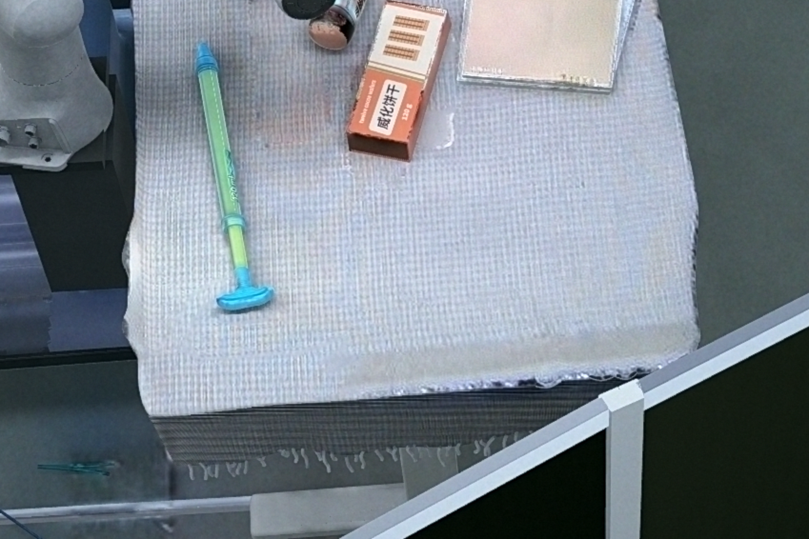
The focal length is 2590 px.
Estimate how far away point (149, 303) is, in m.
3.318
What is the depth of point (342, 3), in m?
3.494
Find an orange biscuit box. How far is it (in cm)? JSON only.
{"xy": [376, 123], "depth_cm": 341.7}
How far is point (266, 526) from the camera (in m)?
3.913
